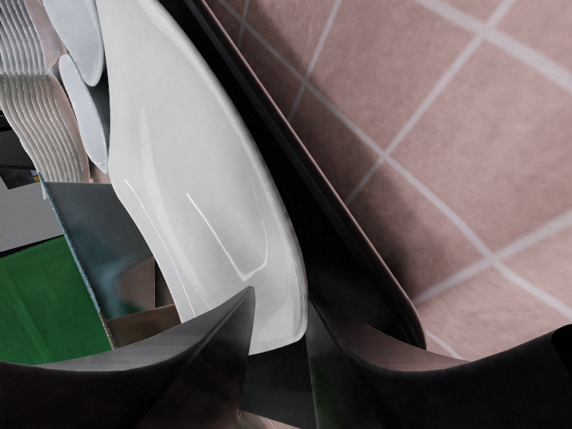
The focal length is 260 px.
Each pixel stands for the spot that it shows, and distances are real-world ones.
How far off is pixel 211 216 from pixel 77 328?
0.557 metres

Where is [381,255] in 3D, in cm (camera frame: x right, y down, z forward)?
(4.0, 1.7, 10.6)

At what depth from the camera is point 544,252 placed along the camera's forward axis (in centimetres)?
6.6

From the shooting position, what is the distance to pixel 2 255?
1.019m

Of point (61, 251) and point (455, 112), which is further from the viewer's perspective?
point (61, 251)

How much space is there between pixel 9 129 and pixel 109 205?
3.118 ft

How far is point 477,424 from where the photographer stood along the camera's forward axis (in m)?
0.016

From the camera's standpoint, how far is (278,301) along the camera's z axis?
141 millimetres

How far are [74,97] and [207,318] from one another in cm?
39.4

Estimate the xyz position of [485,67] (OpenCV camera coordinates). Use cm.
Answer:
(5.2, -3.8, 6.7)

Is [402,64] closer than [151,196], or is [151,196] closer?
[402,64]

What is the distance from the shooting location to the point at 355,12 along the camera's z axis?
8.5cm

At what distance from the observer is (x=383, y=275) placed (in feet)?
0.266

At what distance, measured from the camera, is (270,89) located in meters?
0.123

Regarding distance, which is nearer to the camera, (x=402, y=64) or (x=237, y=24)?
(x=402, y=64)

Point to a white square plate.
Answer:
(176, 146)

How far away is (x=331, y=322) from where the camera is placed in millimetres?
64

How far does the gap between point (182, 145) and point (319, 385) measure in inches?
6.51
